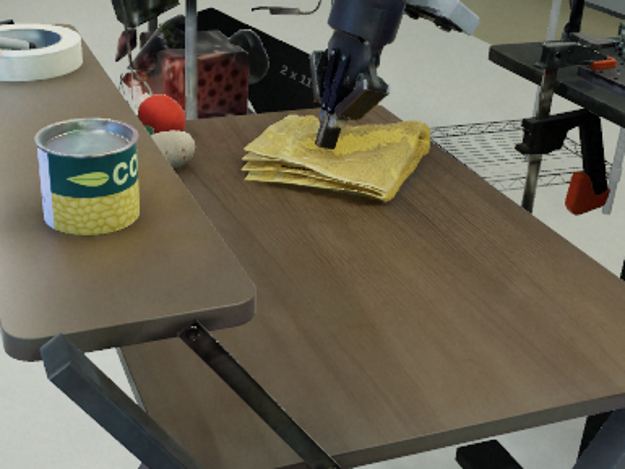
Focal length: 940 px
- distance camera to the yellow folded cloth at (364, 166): 40.0 inches
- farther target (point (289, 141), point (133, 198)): point (289, 141)
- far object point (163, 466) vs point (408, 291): point (408, 291)
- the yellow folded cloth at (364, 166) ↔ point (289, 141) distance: 3.9 inches
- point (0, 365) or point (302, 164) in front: point (302, 164)
